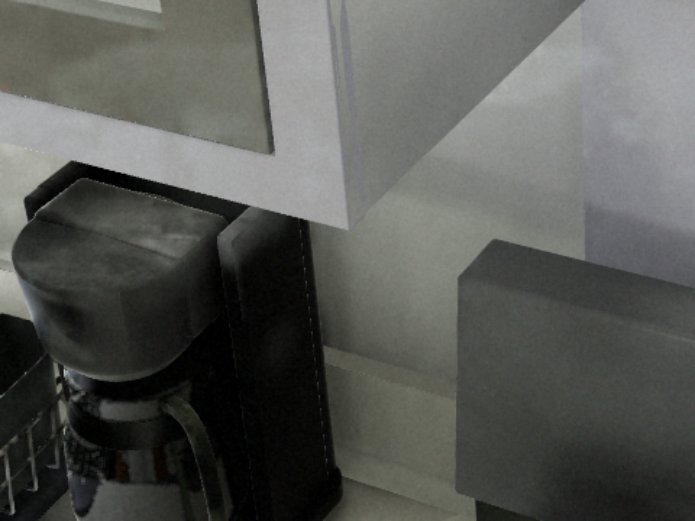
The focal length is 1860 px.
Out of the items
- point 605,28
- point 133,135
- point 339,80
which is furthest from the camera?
point 605,28

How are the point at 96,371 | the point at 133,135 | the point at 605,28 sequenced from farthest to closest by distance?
the point at 96,371
the point at 605,28
the point at 133,135

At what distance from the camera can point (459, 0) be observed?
40.56 inches

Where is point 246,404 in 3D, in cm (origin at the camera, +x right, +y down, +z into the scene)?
(-7.4, 10.6, 136.9)

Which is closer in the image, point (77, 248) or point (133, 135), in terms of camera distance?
point (133, 135)

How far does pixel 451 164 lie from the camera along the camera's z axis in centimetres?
135.4

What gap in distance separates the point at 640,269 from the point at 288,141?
0.424 meters

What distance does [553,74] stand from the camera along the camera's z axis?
1265mm

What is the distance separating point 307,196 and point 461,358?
369 millimetres

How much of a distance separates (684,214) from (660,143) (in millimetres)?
55

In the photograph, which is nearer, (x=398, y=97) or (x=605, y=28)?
(x=398, y=97)

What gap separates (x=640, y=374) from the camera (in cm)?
124.6

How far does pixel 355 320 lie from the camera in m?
1.492

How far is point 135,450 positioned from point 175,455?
0.030m

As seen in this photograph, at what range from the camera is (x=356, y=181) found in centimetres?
97.5

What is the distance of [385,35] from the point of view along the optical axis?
966mm

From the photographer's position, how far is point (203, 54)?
3.173 ft

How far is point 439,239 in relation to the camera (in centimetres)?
139.9

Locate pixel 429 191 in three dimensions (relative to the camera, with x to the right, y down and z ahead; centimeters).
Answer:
(6.1, -5.1, 137.9)

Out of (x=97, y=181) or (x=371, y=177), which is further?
(x=97, y=181)

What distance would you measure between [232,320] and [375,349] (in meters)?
0.200

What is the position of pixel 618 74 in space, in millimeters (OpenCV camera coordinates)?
(180, -124, 1238)

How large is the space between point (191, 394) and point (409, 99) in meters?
0.424
